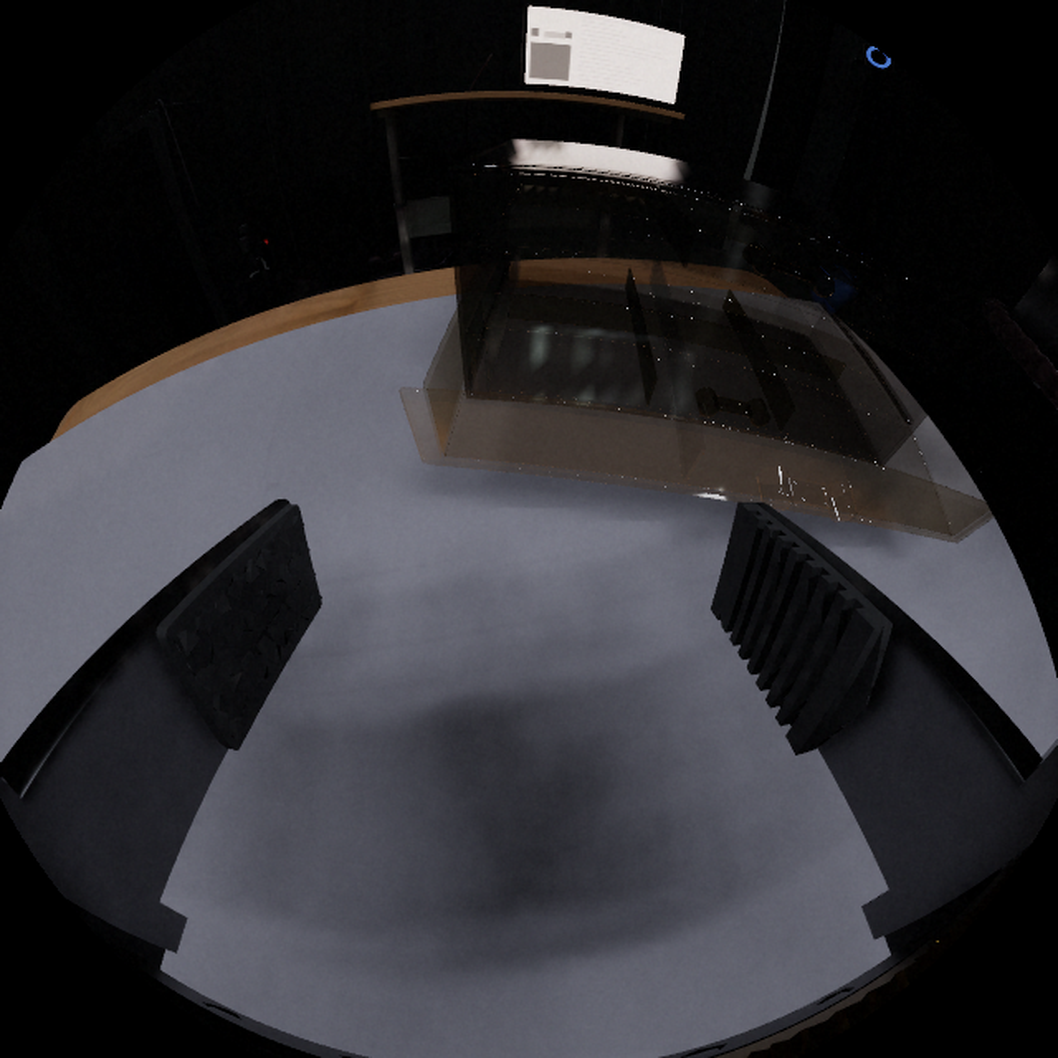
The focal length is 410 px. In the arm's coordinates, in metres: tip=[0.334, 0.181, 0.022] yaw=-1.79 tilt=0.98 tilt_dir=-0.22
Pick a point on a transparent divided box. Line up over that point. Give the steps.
Transparent divided box: at (809, 367)
Spot straight below the gripper: (518, 645)
Offset right in the image ≈ 0.118 m
Offset up in the image ≈ 0.091 m
Image right, in the arm's axes = (cos(yaw), sin(yaw)) = (cos(-1.79), sin(-1.79)) = (-0.217, -0.976)
Image up, in the arm's axes = (-sin(yaw), cos(yaw)) = (0.976, -0.217)
Move = offset right · image right + offset up · image up = 0.118 · (-0.217, -0.976) + 0.091 · (0.976, -0.217) = (0.063, -0.135) m
New position = tip + move = (0.334, 0.181) + (0.063, -0.135) = (0.397, 0.046) m
Distance to move = √(0.063² + (-0.135)²) = 0.149 m
Lined up to begin with (within 0.02 m)? 0.149 ≥ 0.02, so no
